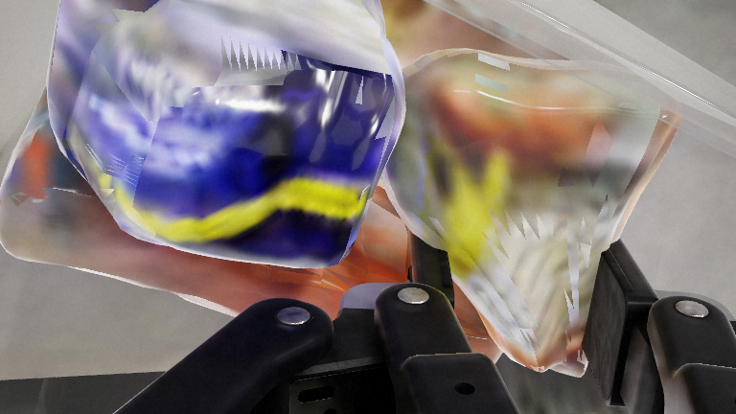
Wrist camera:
what is distance of the spot at column 448, row 15 to the camera
No need to be exact.
approximately 20 cm
distance from camera to the spot at column 110, row 111? No need to be exact.
approximately 12 cm
Give an estimate of the distance between the spot at column 641, row 313 and the spot at column 448, row 15. No need to be exact.
approximately 10 cm
The spot at column 526, row 233 is how far from the camera? No need to be exact.
approximately 15 cm
how far is the spot at column 526, row 233 from the spot at column 200, row 7 in real life
No need to be exact.
approximately 7 cm
Need depth of the spot at column 641, row 313 from the camera. No need to be exact.
approximately 14 cm
